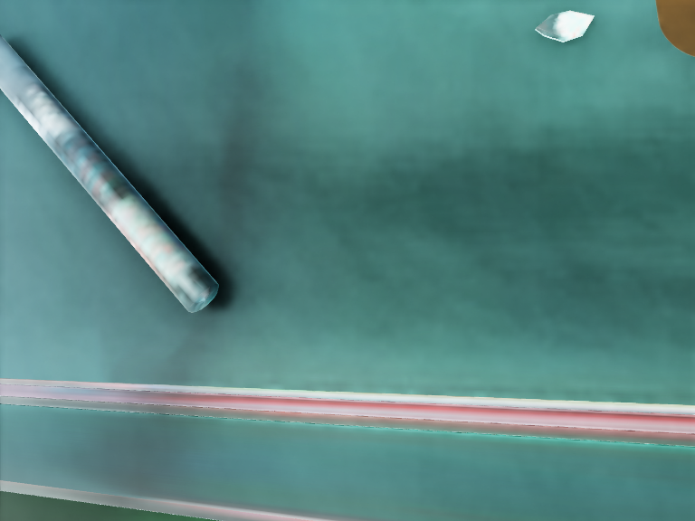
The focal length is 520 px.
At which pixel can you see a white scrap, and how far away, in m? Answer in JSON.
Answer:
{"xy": [557, 26], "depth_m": 0.136}

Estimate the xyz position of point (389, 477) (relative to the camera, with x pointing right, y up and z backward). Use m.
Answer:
(0.013, -0.066, -0.159)

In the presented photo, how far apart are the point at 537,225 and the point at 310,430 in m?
0.094

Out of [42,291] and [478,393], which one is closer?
[478,393]

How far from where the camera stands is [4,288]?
0.687ft

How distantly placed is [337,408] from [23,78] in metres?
0.162

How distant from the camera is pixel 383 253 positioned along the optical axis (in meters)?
0.157

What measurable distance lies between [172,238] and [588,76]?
0.133 metres

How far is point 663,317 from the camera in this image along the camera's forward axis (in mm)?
133

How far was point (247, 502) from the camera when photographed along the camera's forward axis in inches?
6.92

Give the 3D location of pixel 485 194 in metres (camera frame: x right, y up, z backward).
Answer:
(0.039, 0.019, -0.146)

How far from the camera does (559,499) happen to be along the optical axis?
14.3cm

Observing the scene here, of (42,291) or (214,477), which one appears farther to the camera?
(42,291)

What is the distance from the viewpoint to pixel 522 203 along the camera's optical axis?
0.143 meters

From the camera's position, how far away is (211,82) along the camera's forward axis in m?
0.174

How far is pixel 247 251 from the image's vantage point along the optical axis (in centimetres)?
17.2

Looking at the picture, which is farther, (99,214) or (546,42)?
(99,214)

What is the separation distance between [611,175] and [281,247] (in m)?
0.097
